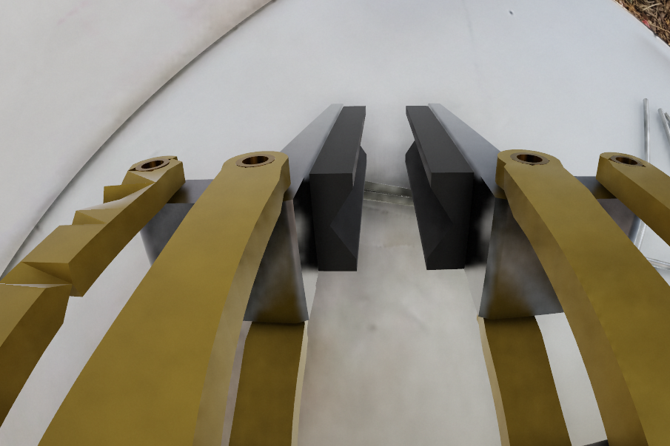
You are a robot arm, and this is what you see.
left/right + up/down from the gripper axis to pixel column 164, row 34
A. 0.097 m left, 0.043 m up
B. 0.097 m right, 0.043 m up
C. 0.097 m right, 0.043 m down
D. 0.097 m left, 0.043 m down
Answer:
A
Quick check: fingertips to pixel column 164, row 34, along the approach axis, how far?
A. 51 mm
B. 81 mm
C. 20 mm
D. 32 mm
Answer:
D
